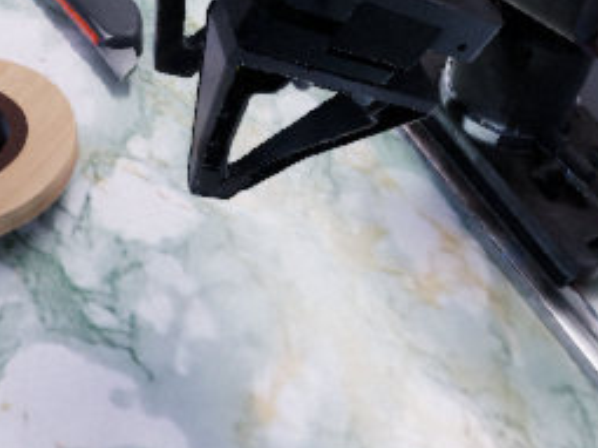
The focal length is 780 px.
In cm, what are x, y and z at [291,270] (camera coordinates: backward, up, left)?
(-34.8, -2.1, 0.3)

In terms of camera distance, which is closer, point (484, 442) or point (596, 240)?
point (484, 442)

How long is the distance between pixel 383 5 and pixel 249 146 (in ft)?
0.71

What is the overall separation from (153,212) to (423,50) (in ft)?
0.65

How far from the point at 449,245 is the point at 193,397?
0.14 m

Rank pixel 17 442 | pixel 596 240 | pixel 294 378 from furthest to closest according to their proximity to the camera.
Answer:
pixel 596 240
pixel 294 378
pixel 17 442

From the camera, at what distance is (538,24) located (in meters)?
0.32

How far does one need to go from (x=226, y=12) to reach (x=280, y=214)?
7.50 inches

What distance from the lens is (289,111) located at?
406 mm

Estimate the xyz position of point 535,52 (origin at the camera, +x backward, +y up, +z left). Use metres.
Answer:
(-0.323, 0.073, -0.101)

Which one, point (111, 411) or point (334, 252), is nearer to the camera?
point (111, 411)

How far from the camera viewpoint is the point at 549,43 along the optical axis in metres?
0.33

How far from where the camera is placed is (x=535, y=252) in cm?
36.7

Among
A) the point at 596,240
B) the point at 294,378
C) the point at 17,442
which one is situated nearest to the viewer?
the point at 17,442

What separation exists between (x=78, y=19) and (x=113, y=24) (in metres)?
0.02

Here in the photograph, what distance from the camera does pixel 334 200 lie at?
1.227ft

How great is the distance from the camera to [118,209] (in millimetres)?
360

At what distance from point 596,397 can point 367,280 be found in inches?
4.31

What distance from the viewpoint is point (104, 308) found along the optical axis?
33.0cm

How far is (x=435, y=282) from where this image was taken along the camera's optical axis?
351mm

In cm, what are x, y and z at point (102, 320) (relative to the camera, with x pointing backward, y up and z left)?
(-32.6, -3.9, 8.0)

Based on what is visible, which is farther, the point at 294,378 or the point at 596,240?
the point at 596,240

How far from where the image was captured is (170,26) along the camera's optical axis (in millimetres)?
263
